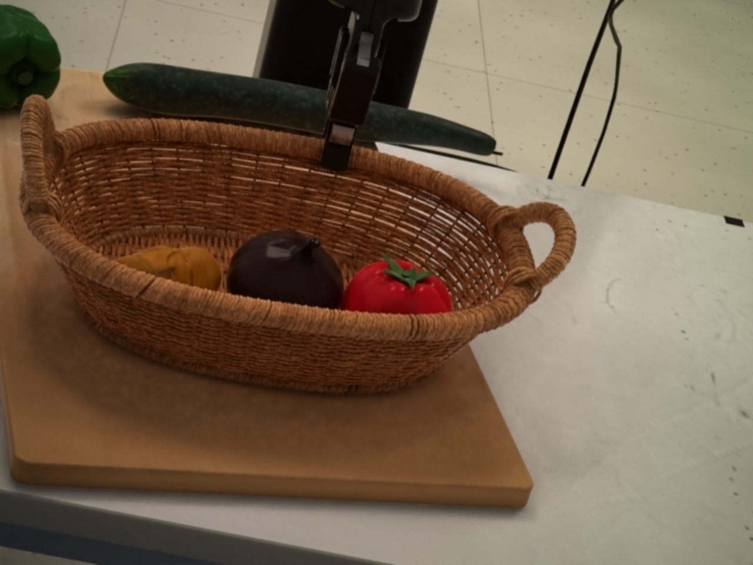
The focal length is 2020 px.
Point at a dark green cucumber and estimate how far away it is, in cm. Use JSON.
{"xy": [218, 93], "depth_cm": 172.5}
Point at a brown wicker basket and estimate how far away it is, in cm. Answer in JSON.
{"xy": [91, 273], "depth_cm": 133.8}
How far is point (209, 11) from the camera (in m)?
3.269
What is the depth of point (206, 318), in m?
1.351
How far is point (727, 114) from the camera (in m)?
3.421
